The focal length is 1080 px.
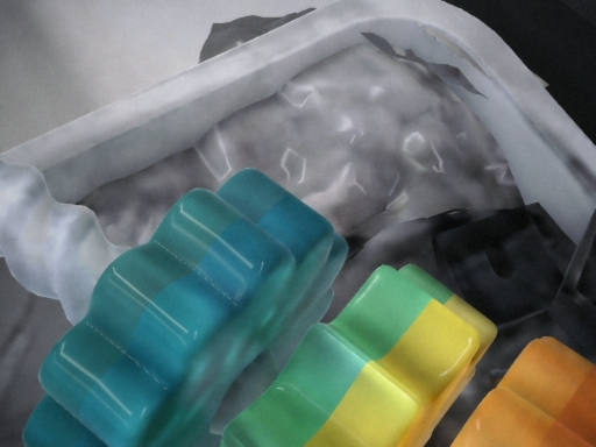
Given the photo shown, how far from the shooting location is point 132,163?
403 millimetres

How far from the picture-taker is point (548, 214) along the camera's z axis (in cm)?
40.6

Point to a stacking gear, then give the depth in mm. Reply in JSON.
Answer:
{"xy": [361, 375], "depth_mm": 241}

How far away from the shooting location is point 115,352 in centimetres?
25.5

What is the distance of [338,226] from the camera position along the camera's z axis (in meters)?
0.40

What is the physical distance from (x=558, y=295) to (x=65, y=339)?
0.581 ft

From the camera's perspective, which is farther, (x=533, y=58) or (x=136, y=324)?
(x=533, y=58)

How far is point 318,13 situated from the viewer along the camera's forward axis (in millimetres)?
424

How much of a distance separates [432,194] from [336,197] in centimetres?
3.6

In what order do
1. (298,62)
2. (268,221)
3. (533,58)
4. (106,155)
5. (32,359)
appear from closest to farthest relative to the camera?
(268,221), (106,155), (298,62), (32,359), (533,58)

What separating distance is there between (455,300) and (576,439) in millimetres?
63

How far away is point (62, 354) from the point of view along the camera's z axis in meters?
0.25

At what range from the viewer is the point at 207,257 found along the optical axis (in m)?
0.26

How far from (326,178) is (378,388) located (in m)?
0.17

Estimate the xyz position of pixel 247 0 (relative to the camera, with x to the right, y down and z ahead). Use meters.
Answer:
(-0.037, -0.162, 0.788)

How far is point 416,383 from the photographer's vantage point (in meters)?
0.25

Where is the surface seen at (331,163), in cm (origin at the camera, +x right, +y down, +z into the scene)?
(1.2, -2.2, 40.2)

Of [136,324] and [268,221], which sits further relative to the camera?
[268,221]
